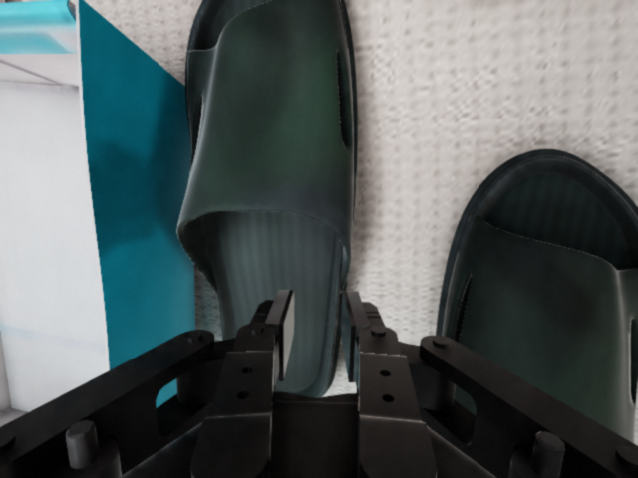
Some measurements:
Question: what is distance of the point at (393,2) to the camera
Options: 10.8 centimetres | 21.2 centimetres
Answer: 21.2 centimetres

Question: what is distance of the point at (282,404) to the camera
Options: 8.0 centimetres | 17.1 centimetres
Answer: 8.0 centimetres

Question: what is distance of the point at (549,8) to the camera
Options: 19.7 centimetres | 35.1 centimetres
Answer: 19.7 centimetres

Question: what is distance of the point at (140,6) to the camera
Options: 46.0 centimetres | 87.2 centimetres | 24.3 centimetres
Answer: 24.3 centimetres

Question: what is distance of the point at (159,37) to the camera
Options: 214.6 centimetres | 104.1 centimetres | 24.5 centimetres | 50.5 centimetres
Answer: 24.5 centimetres

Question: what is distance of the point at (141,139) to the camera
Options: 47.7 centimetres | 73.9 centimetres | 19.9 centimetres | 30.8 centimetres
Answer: 19.9 centimetres

